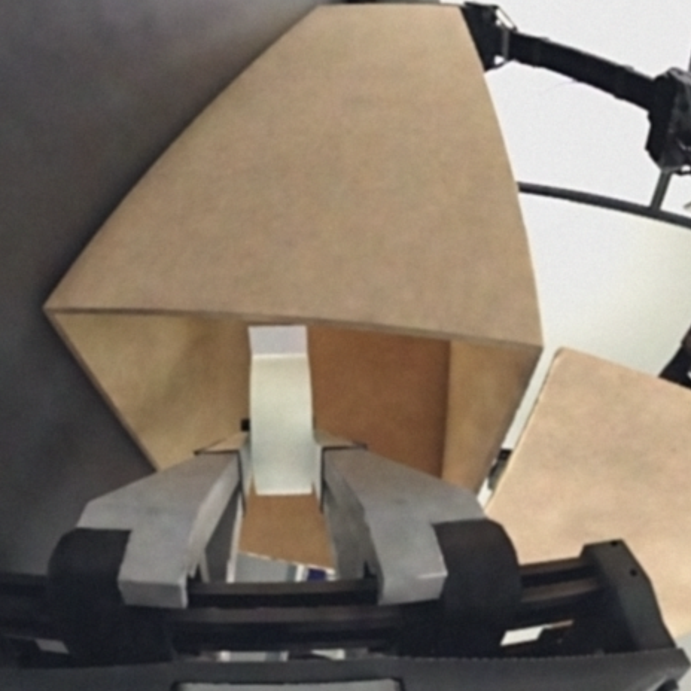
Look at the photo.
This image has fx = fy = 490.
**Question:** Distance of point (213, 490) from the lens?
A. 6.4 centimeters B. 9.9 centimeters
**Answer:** B

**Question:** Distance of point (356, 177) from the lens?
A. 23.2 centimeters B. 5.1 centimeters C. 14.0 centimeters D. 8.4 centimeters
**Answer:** C

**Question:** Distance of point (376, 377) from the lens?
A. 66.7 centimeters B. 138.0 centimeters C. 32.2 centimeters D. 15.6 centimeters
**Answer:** C

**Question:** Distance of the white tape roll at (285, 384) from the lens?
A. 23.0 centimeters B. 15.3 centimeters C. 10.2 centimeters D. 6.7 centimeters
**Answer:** B

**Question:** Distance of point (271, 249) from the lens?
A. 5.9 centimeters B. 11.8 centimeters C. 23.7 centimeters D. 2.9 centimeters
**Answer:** B

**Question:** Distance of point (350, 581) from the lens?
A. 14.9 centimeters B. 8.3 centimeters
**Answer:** B

